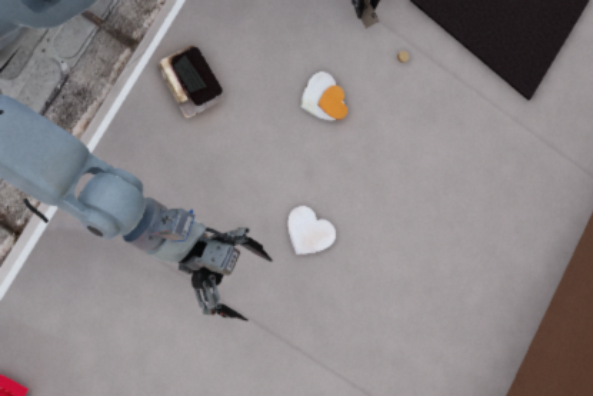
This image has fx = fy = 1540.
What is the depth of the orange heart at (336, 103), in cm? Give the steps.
True size ≈ 5.7 cm
Endpoints: (324, 91), (347, 114)
Size in the image = sqrt((347 - 324)^2 + (114 - 91)^2) = 33 px
Distance from the camera = focal length * true size / size in the image = 1540 * 5.7 / 33 = 266.0 cm
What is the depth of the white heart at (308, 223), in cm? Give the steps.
True size ≈ 8.2 cm
Endpoints: (303, 206), (318, 251)
Size in the image = sqrt((318 - 303)^2 + (251 - 206)^2) = 47 px
Distance from the camera = focal length * true size / size in the image = 1540 * 8.2 / 47 = 268.7 cm
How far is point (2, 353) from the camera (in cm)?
238.1
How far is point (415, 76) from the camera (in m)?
2.78
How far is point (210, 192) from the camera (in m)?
2.58
